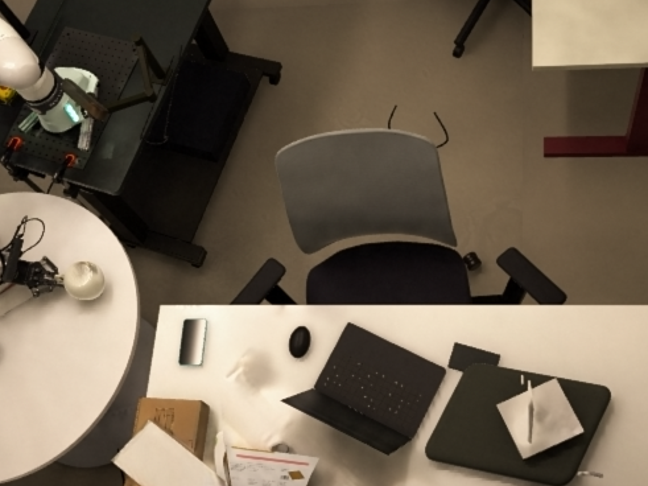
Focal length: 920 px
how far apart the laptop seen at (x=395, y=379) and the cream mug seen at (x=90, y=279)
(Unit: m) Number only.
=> 0.92
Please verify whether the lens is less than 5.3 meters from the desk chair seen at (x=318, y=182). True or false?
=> True.
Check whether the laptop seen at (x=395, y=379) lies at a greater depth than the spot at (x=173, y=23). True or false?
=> False.
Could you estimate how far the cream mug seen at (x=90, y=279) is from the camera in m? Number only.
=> 2.67
